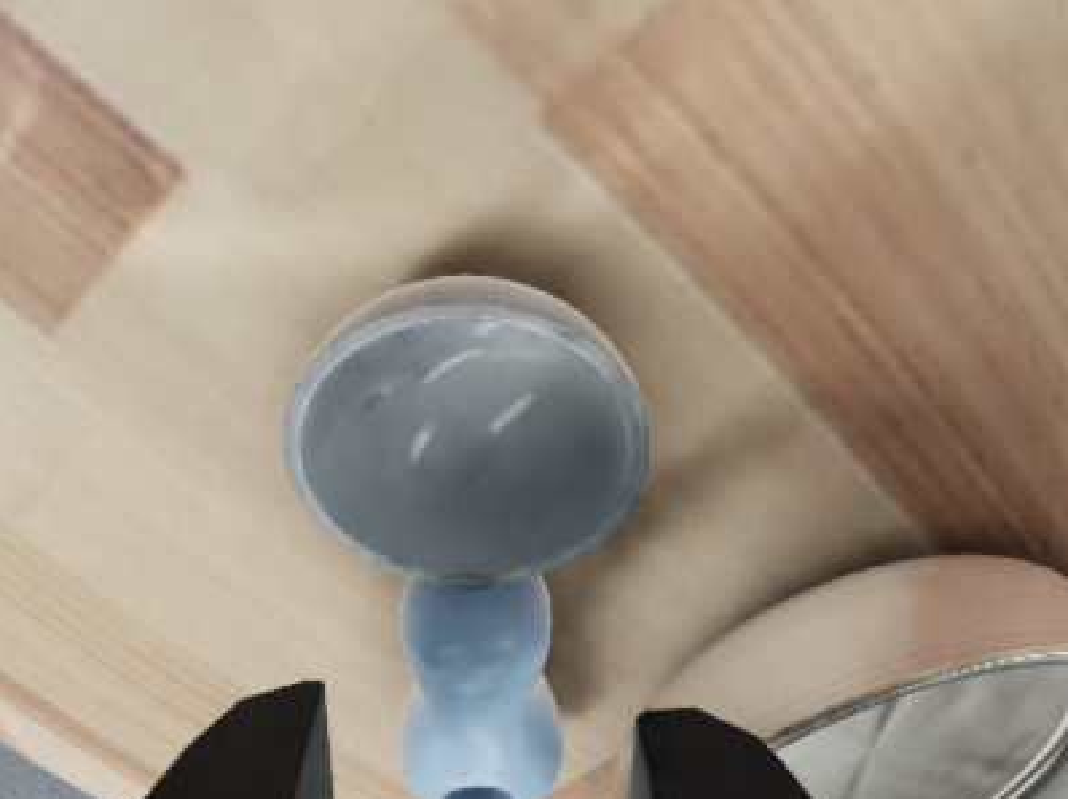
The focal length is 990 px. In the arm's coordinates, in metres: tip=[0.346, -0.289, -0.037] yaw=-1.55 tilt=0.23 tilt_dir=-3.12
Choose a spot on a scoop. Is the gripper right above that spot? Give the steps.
Scoop: at (441, 433)
Where the gripper would land: (476, 693)
Offset right in the picture ≈ -0.004 m
Offset up in the picture ≈ 0.025 m
Picture right, in the arm's axes = (cos(yaw), sin(yaw)) = (cos(-1.55), sin(-1.55)) = (0.021, -1.000)
Picture up, in the arm's axes = (-sin(yaw), cos(yaw)) = (1.000, 0.021)
Move = offset right × picture right + offset up × picture up = -0.004 × (0.021, -1.000) + 0.025 × (1.000, 0.021) = (0.025, 0.005) m
New position = tip + move = (0.346, -0.289) + (0.025, 0.005) = (0.371, -0.284) m
Length of the move = √(0.025² + 0.005²) = 0.025 m
Lined up (within 0.02 m)? 0.025 ≥ 0.02, so no
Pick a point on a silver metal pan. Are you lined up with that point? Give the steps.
Silver metal pan: at (967, 706)
Where the gripper would land: (476, 693)
Offset right in the picture ≈ 0.082 m
Offset up in the picture ≈ -0.033 m
Picture right, in the arm's axes = (cos(yaw), sin(yaw)) = (cos(-1.55), sin(-1.55)) = (0.021, -1.000)
Picture up, in the arm's axes = (-sin(yaw), cos(yaw)) = (1.000, 0.021)
Move = offset right × picture right + offset up × picture up = 0.082 × (0.021, -1.000) + (-0.033) × (1.000, 0.021) = (-0.031, -0.083) m
New position = tip + move = (0.346, -0.289) + (-0.031, -0.083) = (0.315, -0.372) m
Length of the move = √((-0.031)² + (-0.083)²) = 0.089 m
Lined up (within 0.02 m)? 0.089 ≥ 0.02, so no
